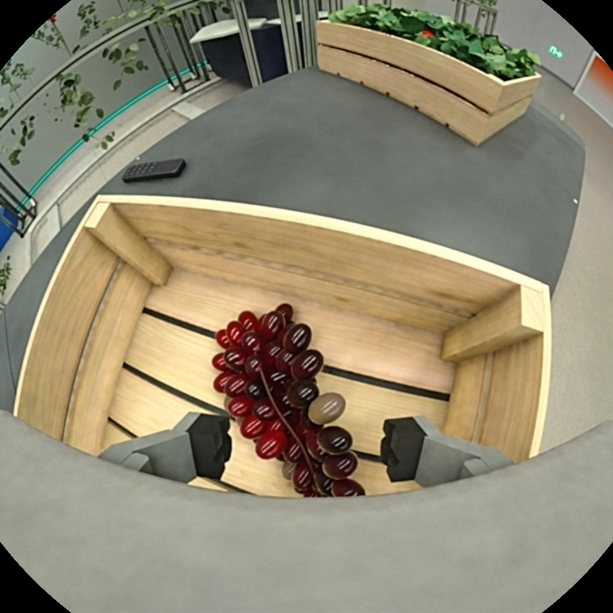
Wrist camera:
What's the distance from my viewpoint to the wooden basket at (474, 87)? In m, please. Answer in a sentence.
It's 0.267m away.
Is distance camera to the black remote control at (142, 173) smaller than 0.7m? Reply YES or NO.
YES
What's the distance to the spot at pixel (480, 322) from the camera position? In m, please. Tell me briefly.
Around 0.170m.
